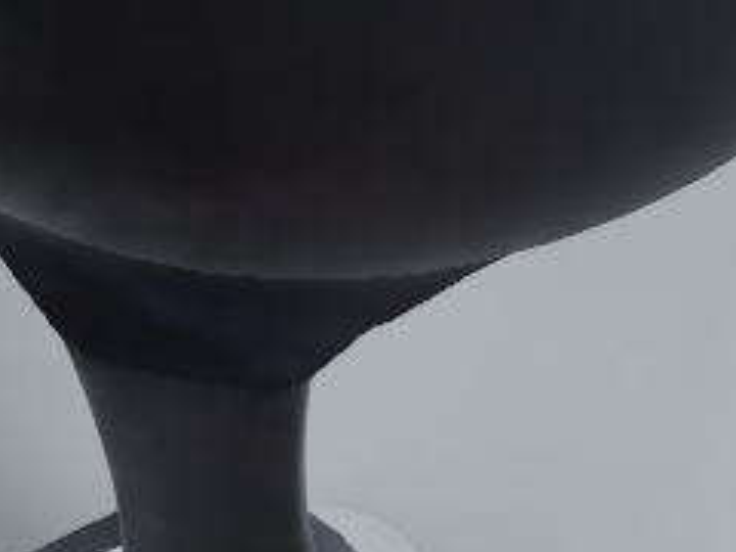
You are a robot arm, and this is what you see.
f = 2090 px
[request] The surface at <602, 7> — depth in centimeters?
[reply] Approximately 10.9 centimetres.
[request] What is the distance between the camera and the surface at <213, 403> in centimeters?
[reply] 14.4 centimetres from the camera.
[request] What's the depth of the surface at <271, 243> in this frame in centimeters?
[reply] I'd say 12.5 centimetres.
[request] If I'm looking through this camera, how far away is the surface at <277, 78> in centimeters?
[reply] I'd say 11.0 centimetres.
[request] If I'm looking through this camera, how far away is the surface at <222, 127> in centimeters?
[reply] The depth is 11.4 centimetres.
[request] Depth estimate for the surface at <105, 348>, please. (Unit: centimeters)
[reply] Roughly 14.2 centimetres.
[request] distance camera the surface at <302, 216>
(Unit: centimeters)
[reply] Maybe 12.1 centimetres.
